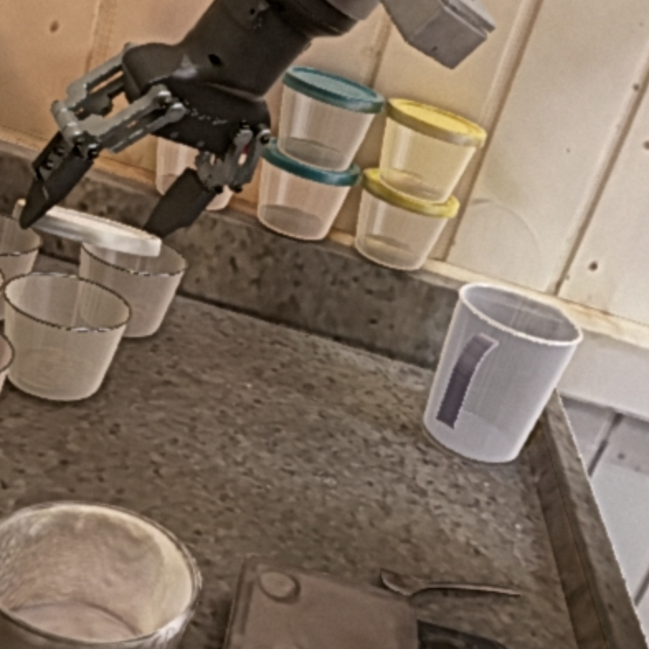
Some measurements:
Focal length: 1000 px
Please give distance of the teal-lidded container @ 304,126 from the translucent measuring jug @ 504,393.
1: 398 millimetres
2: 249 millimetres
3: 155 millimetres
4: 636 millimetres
2

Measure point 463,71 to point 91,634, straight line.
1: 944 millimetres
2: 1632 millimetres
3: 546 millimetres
3

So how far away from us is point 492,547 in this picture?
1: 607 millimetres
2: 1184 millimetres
1

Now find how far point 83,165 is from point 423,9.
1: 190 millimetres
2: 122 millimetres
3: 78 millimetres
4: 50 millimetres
1

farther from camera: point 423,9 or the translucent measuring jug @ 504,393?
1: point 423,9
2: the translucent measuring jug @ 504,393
2

